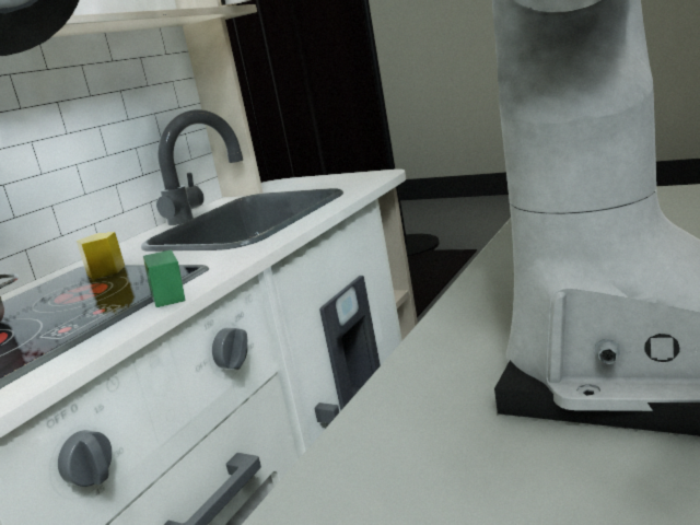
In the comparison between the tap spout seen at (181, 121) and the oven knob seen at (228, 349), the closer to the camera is the oven knob.
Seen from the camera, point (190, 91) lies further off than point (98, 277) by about 11 inches.
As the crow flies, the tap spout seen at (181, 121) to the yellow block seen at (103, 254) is 11 inches.
